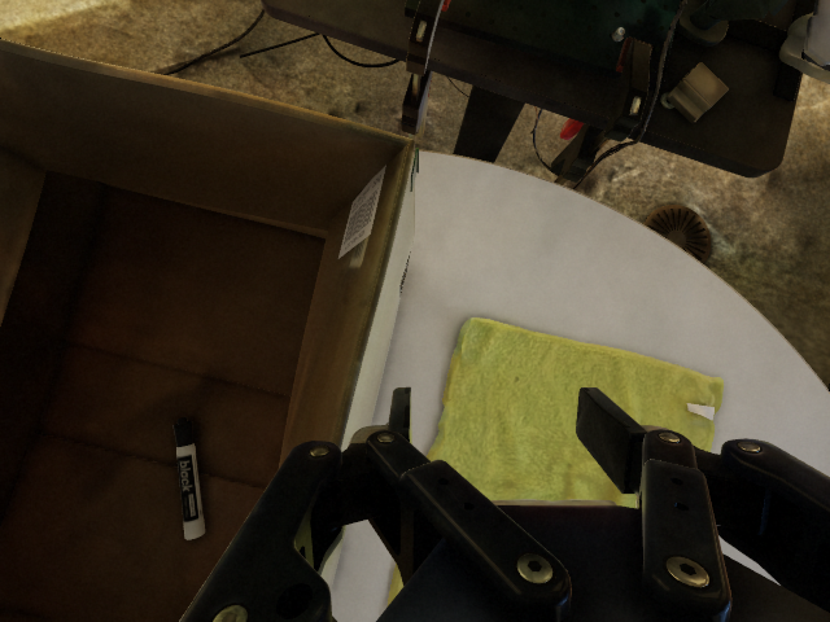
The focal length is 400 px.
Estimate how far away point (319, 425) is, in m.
0.214
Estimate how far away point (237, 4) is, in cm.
124.5
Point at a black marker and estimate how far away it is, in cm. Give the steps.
Location: (189, 461)
Endpoints: (186, 445), (195, 539)
Apparent span = √((195 − 186)² + (539 − 445)²) = 94 px
Real span ≈ 9.2 cm
Distance = focal length × real span / apparent span = 400 × 9.2 / 94 = 39.1 cm
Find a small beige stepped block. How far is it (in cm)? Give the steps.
Location: (693, 96)
Endpoints: (682, 78), (711, 107)
Apparent span = √((711 − 682)² + (107 − 78)²) = 41 px
Real span ≈ 4.5 cm
Distance = focal length × real span / apparent span = 400 × 4.5 / 41 = 43.9 cm
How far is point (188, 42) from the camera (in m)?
1.226
